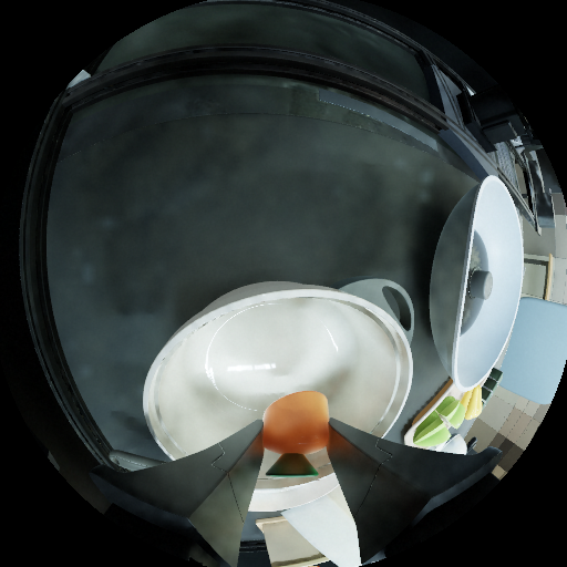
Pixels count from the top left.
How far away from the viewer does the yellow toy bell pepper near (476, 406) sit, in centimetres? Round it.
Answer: 16 cm
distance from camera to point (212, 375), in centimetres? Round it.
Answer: 11 cm
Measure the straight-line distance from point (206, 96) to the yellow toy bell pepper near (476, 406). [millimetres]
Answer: 464 mm
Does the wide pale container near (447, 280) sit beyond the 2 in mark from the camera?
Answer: yes
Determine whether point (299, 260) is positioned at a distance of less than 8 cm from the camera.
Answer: no
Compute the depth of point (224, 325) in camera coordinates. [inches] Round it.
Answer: 4 in
